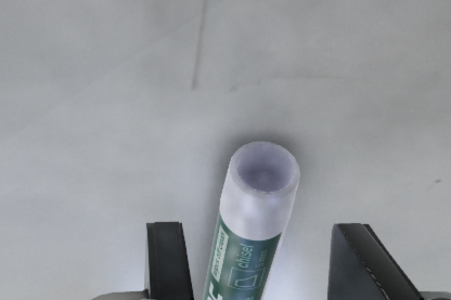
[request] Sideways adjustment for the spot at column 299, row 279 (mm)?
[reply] 23 mm to the right, more or less.
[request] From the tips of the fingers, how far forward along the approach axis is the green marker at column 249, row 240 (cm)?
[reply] Around 1 cm to go.
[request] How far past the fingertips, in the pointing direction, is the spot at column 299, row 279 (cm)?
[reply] Roughly 5 cm.
